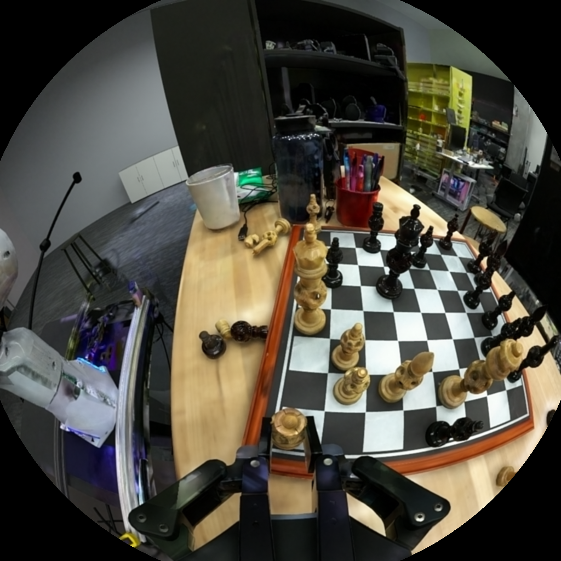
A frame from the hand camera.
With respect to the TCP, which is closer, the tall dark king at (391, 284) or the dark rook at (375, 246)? The tall dark king
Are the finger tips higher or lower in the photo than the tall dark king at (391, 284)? Lower
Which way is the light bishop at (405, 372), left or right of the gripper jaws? Right
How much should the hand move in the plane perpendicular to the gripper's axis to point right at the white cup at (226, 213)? Left by 0.115 m; up by 0.226 m
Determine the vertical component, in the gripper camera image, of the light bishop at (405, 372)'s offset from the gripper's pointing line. Up by 0.031 m
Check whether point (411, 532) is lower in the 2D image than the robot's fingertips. Yes
